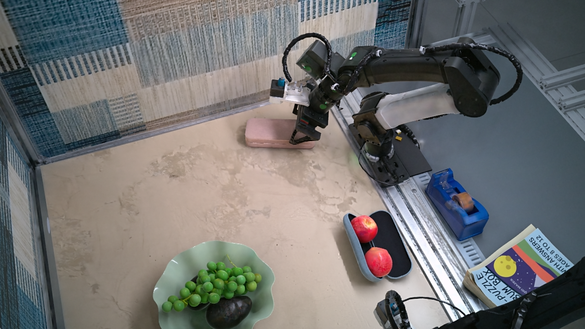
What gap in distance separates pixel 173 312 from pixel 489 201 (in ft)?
2.35

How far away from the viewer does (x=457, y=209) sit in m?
1.31

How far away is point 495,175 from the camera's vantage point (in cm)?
145.2

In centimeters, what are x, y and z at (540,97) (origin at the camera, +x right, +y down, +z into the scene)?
(62.5, -17.0, 161.0)

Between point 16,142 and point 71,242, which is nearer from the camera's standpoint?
point 71,242

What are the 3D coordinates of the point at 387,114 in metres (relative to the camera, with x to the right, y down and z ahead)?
(0.200, -0.106, 1.350)

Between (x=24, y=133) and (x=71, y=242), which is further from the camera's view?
(x=24, y=133)

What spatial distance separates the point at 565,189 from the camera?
4.669ft

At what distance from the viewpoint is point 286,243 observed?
4.420 ft

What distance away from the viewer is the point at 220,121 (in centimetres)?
158.0

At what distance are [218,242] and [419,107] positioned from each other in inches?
19.21

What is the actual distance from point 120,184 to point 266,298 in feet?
1.56

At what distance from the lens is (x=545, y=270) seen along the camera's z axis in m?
1.27

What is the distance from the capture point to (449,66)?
1.16 meters

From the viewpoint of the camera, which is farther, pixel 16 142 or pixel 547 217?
pixel 16 142

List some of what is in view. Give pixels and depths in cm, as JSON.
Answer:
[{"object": "red apple", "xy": [365, 223], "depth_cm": 130.0}]

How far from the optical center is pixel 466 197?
1.32 m

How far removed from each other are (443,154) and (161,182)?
656mm
